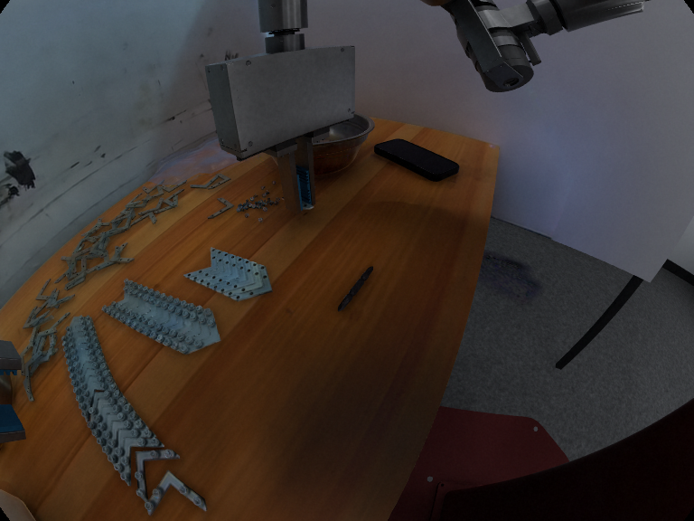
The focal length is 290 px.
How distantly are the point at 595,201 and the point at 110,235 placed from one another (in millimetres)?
975

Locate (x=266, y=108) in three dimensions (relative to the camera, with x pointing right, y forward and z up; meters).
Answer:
(-0.068, 0.216, 0.127)

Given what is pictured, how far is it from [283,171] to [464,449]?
2.023 feet

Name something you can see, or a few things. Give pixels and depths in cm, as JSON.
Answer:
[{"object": "finished bracket", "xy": [127, 467], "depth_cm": 14.2}, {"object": "black phone", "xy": [427, 169], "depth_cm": 43.5}]

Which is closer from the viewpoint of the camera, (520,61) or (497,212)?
(520,61)

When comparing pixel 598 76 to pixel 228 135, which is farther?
pixel 598 76

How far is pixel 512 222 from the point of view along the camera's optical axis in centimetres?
67.4

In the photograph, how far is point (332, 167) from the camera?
0.431 metres

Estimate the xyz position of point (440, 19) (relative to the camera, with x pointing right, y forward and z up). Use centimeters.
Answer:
(19.7, 45.0, 50.8)

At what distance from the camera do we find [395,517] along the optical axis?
40.1 centimetres

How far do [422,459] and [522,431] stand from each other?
0.246 meters

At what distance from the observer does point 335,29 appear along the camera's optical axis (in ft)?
1.846

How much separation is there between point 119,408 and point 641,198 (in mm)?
965

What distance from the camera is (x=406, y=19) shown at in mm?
481

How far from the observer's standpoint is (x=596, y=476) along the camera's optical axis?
0.114 metres

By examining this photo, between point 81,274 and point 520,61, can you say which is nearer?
point 520,61

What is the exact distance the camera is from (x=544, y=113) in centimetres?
47.2

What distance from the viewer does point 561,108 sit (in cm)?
44.2
